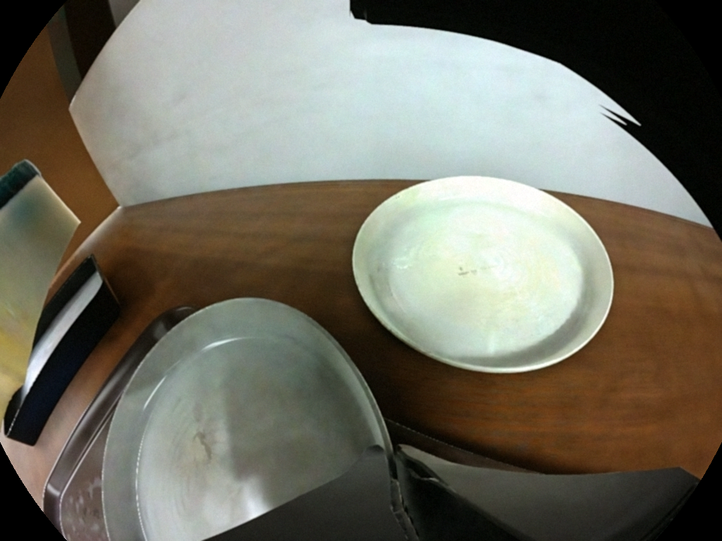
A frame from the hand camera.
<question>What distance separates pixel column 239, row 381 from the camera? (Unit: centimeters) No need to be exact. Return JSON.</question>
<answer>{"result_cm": 12}</answer>
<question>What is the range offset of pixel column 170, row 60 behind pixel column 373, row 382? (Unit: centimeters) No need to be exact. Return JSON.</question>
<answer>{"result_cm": 9}</answer>
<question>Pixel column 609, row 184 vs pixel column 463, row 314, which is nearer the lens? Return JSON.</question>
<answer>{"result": "pixel column 463, row 314"}</answer>
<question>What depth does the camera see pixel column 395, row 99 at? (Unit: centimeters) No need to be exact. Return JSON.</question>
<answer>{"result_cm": 23}</answer>
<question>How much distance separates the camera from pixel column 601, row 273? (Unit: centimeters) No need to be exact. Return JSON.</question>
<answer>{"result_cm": 14}</answer>
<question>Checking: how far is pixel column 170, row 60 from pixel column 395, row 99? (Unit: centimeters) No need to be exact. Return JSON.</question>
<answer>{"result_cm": 32}</answer>
